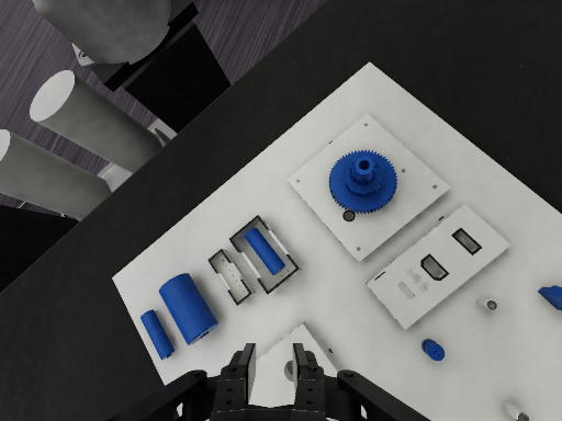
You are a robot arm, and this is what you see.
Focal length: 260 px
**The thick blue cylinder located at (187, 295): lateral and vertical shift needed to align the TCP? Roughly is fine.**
Left by 0.08 metres, up by 0.03 metres

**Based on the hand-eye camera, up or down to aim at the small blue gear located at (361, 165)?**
Up

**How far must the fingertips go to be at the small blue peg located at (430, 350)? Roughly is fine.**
Approx. 0.13 metres

